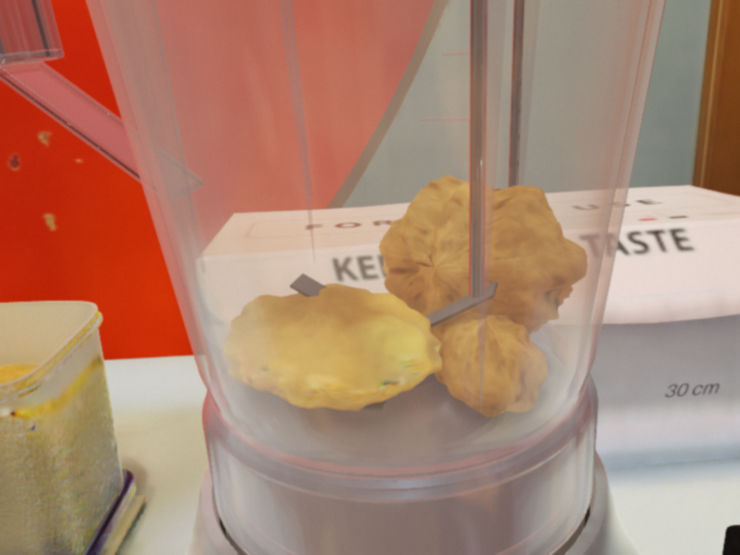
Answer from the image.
Input: Tell me if point (77, 390) is farther away than point (219, 533).
1. Yes
2. No
Output: 1. Yes
Input: Tell me if point (58, 345) is farther away than point (46, 416).
1. No
2. Yes
Output: 2. Yes
Input: Depth of point (37, 325) from the viewer?
1. 89 cm
2. 19 cm
3. 41 cm
4. 9 cm
Output: 3. 41 cm
